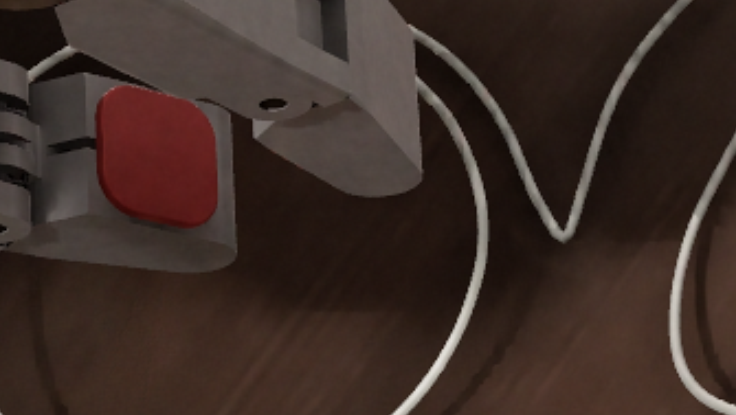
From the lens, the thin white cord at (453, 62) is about 35.1 in away.
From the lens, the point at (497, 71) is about 35.0 in away.
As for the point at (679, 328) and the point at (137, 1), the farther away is the point at (679, 328).
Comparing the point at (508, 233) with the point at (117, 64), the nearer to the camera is the point at (117, 64).
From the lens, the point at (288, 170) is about 35.5 in away.
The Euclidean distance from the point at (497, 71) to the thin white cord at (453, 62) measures 0.4 in.
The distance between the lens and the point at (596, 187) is 33.9 in.
